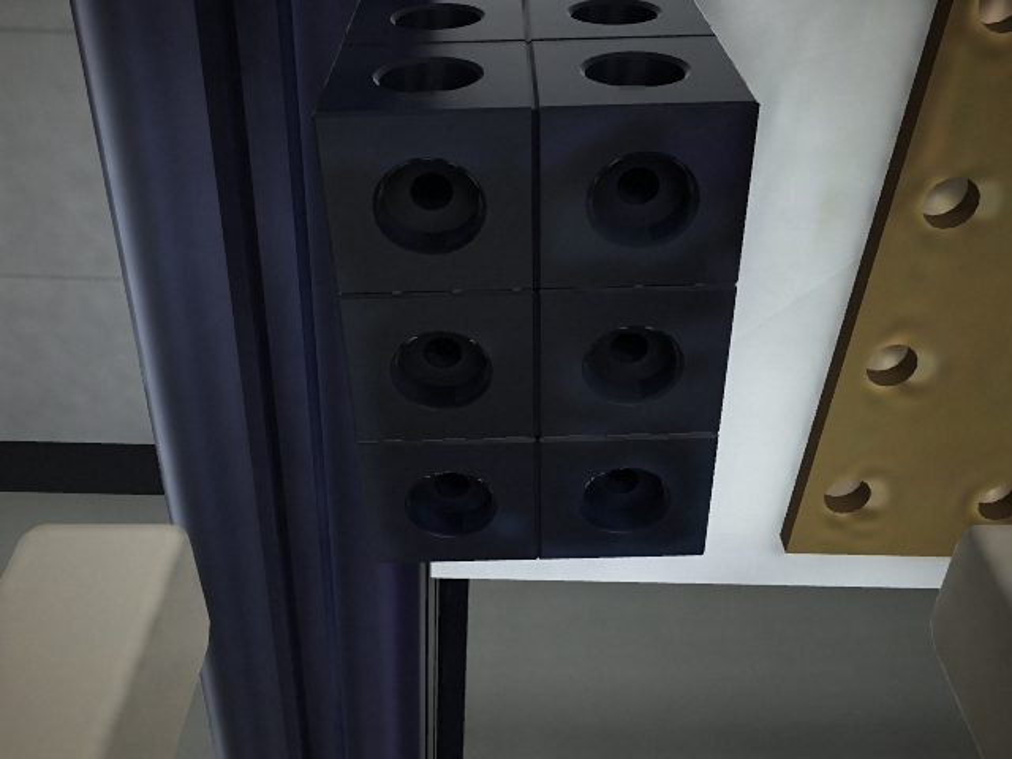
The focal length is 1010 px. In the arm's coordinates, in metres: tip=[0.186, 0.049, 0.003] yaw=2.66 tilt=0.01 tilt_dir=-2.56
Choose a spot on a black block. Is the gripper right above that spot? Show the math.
Black block: pixel (589, 313)
Going straight down, the gripper lands at: (568, 523)
Gap right in the image ≈ 0.001 m
Gap up in the image ≈ 0.029 m
Image right, in the arm's axes = (cos(yaw), sin(yaw)) = (cos(2.66), sin(2.66)) = (-0.886, 0.463)
Image up, in the arm's axes = (-sin(yaw), cos(yaw)) = (-0.463, -0.886)
Move = gap right × image right + gap up × image up = 0.001 × (-0.886, 0.463) + 0.029 × (-0.463, -0.886) = (-0.014, -0.025) m
Target = tip + move = (0.186, 0.049) + (-0.014, -0.025) = (0.172, 0.024) m
Length of the move = √((-0.014)² + (-0.025)²) = 0.029 m
Lined up (within 0.02 m)? 0.029 ≥ 0.02, so no
